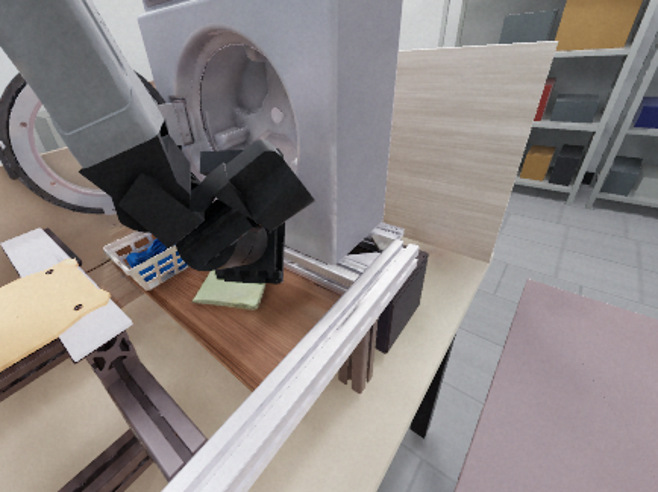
Q: At what distance from the camera does the cream plastic basket at pixel (134, 273) appear?
A: Somewhere near 16.3 inches.
Q: Is the gap between the camera and the surface at (153, 417) smaller than 20 inches?
A: yes
Q: Compute the depth of the surface at (90, 270) in camera coordinates.
A: Close to 20.7 inches.
Q: What distance is there between the surface at (570, 282) and the cream plastic basket at pixel (134, 273)?
A: They're about 80.0 inches apart.
Q: Can you tell how far the surface at (461, 391) is from the camera?
A: It's about 52.0 inches away.
Q: Give me the range from the camera to the surface at (191, 94).
A: It's 19.2 inches away.
Q: What's the camera depth reading for the surface at (570, 282)?
A: Around 72.4 inches.
Q: Can you tell how far the surface at (293, 106) is from the camera?
A: I'd say 14.2 inches.
